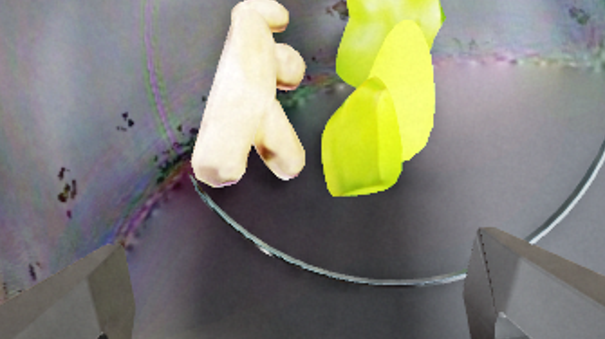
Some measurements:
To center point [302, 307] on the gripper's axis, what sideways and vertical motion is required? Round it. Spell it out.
One centimetre right, eleven centimetres down.
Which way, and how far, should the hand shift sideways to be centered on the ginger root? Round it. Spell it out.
Two centimetres left.
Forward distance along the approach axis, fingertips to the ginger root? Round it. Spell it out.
Fifteen centimetres.
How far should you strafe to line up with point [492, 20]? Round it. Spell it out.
Ten centimetres right.
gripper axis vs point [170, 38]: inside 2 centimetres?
No.
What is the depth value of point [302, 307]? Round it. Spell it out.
Twenty-three centimetres.
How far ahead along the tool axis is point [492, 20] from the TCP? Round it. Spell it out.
Nineteen centimetres.
